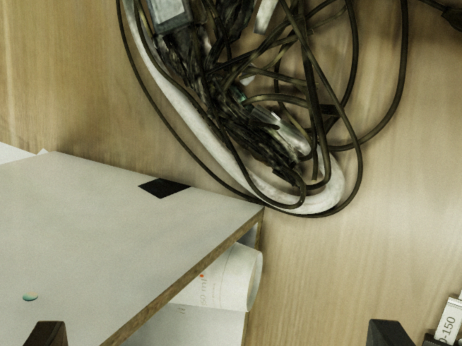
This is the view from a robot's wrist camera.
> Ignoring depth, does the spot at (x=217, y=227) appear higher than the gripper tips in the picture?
Yes.
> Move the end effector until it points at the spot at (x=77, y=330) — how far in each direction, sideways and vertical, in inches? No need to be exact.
Needs 3 inches left and 3 inches down to point at the spot at (x=77, y=330).
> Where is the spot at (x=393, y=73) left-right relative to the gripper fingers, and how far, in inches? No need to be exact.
I'd say 6 inches right.
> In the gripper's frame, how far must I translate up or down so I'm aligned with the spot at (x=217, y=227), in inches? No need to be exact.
For the arm to point straight at the spot at (x=217, y=227), its up/down shift in the gripper frame is 4 inches down.
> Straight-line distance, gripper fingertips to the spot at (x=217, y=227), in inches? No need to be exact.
10 inches in a straight line.
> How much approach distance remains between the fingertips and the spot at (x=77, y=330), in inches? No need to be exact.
4 inches or so.
